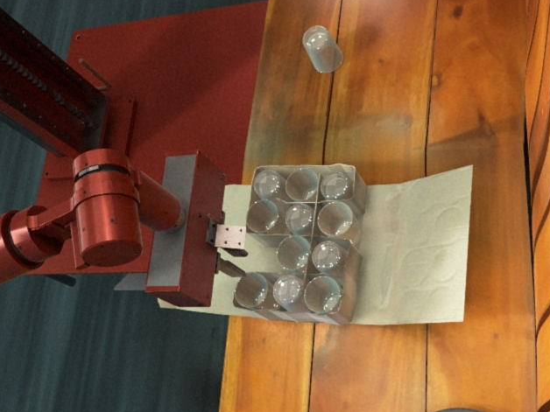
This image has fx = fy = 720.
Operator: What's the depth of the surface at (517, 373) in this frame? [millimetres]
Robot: Roughly 872 mm.
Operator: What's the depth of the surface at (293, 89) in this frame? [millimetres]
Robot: Roughly 1144 mm.
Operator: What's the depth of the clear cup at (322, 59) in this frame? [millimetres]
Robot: Roughly 1098 mm.
